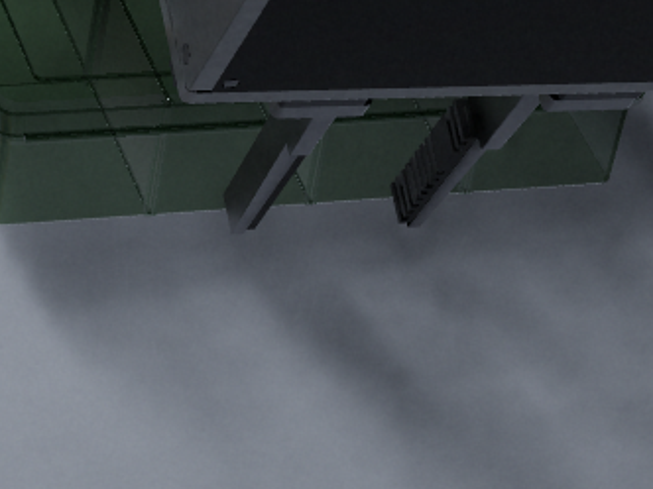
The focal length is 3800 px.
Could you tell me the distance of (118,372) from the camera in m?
1.07

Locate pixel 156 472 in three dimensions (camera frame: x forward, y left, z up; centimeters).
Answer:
(104.4, 4.7, -6.3)

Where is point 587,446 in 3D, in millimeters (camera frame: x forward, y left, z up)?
(1062, -73, -57)

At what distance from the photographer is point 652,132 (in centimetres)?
116.7

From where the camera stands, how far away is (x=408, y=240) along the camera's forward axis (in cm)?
112.2

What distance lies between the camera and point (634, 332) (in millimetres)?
1099

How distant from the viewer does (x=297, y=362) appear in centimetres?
108.0

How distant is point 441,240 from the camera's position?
1.12 metres

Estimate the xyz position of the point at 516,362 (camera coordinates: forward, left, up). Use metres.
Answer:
(1.086, -0.054, -0.034)

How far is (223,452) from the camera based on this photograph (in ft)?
3.45

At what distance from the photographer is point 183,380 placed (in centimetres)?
107.2

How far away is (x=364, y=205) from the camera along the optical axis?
113.3cm
